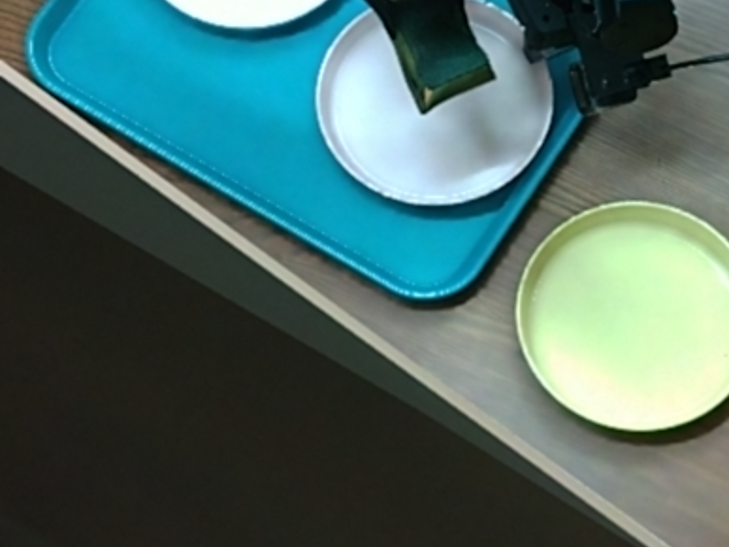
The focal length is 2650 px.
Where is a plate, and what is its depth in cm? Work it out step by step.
Position in the image: (616, 359)
Endpoints: (553, 232), (721, 399)
Apparent span = √((721 − 553)² + (399 − 232)²) = 237 px
Real span ≈ 18.1 cm
Depth = focal length × real span ÷ apparent span = 2650 × 18.1 ÷ 237 = 202.4 cm
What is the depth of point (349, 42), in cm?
209.3
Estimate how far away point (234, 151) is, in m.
2.06
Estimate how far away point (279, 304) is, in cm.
115.2
